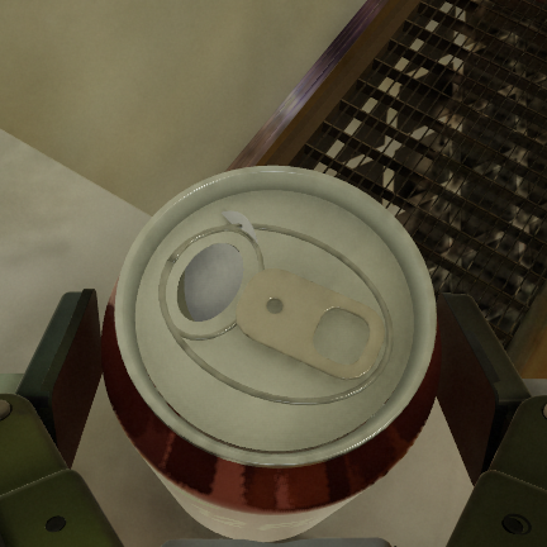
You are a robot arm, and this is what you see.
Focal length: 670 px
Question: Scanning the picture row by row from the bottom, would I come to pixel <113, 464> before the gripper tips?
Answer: Yep

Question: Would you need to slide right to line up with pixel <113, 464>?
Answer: Nope

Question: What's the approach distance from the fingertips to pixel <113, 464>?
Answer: 3.1 cm

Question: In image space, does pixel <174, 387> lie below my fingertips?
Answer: Yep

